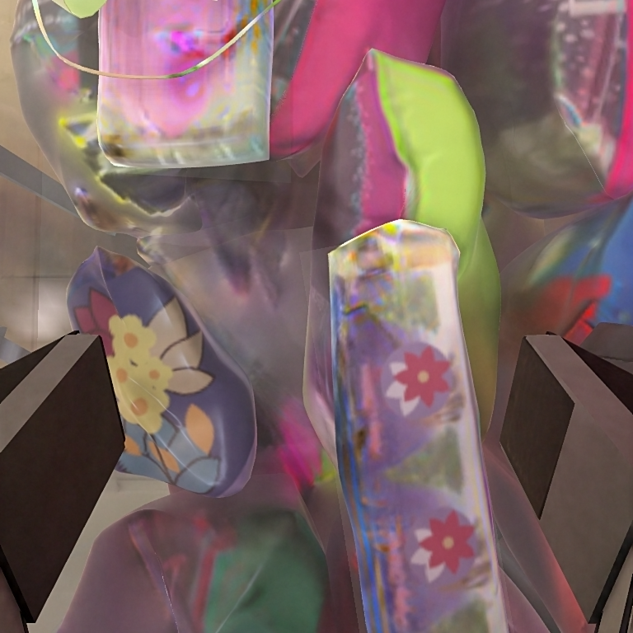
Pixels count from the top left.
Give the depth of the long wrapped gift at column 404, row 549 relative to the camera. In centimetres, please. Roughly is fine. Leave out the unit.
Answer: 16
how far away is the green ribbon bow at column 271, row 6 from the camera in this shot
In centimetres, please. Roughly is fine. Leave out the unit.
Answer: 16
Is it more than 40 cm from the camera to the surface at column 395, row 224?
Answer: nope
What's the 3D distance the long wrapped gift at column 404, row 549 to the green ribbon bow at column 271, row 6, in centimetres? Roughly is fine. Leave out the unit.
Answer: 19
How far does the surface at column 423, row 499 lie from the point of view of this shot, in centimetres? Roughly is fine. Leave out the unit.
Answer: 17
